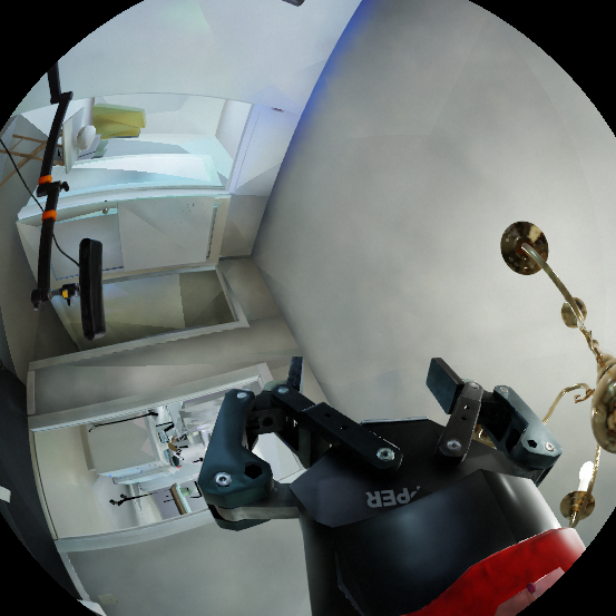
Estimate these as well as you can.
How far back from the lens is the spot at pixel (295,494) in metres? around 0.059 m
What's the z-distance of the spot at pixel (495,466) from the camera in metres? around 0.058 m
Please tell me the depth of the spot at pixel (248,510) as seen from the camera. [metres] around 0.058 m
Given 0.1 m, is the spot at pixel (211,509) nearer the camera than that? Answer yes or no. yes
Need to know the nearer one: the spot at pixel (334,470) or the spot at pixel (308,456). the spot at pixel (334,470)
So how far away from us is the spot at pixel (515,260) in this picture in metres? around 0.283 m
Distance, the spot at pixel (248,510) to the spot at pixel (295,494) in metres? around 0.017 m
